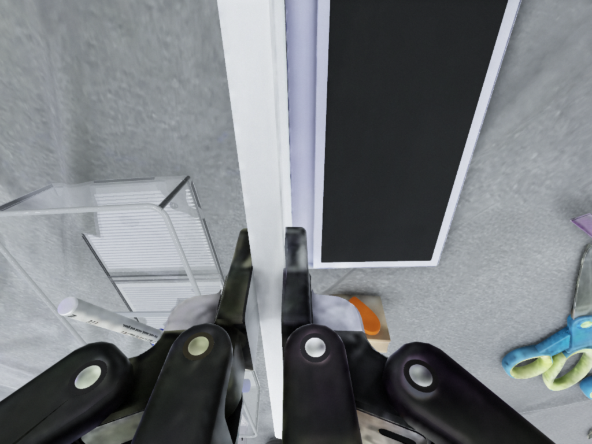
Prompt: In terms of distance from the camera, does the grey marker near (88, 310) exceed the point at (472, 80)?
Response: Yes

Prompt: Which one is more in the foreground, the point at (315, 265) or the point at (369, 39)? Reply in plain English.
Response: The point at (369, 39) is nearer the lens.

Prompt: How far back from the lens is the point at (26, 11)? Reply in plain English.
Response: Maybe 16.4 cm.

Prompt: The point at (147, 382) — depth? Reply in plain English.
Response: 5.5 cm, roughly.

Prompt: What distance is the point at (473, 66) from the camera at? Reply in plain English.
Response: It's about 15.5 cm away.

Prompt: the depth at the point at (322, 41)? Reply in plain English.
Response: Its depth is about 15.0 cm.

